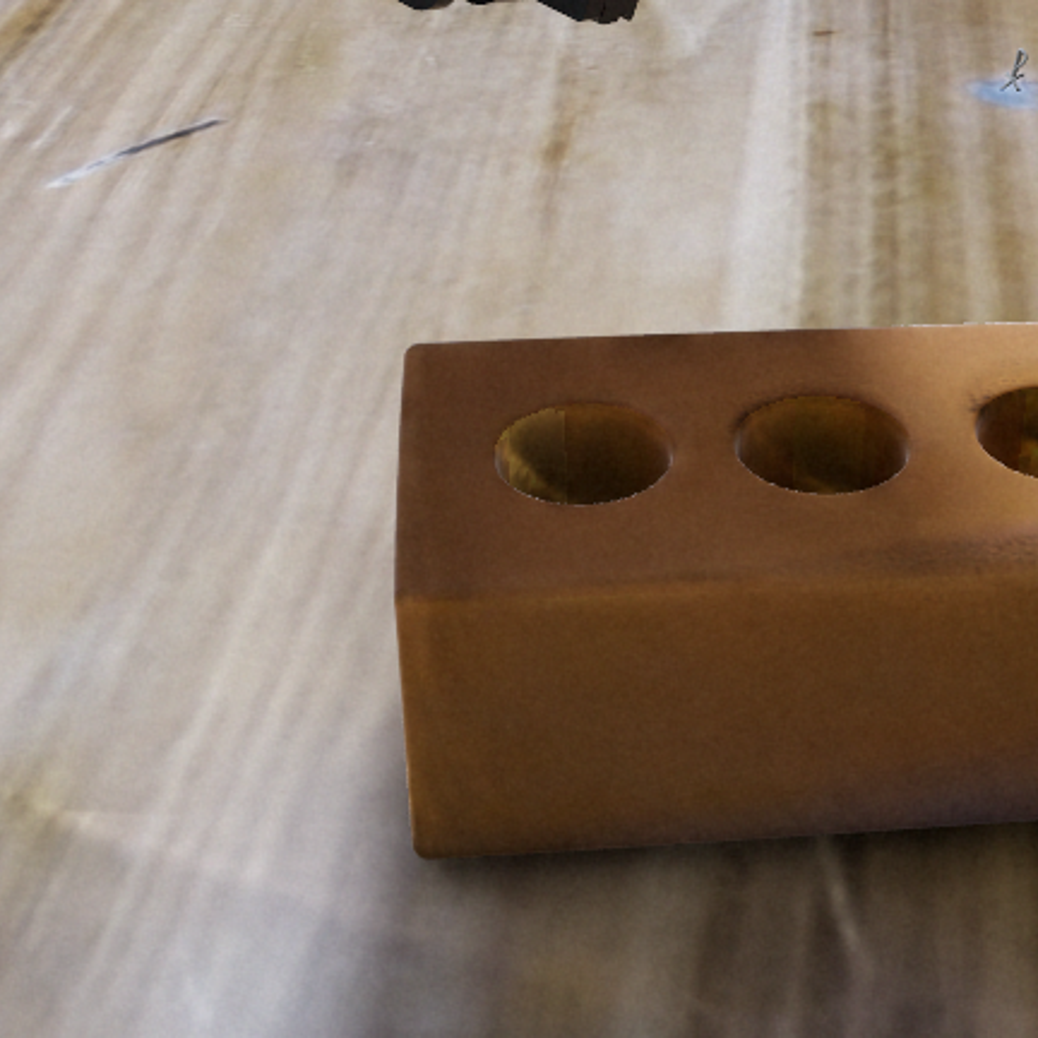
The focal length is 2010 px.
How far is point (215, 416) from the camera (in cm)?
30.8
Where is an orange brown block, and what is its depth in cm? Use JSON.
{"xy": [652, 565], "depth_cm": 21.7}
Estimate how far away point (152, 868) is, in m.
0.233
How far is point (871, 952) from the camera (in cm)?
22.5
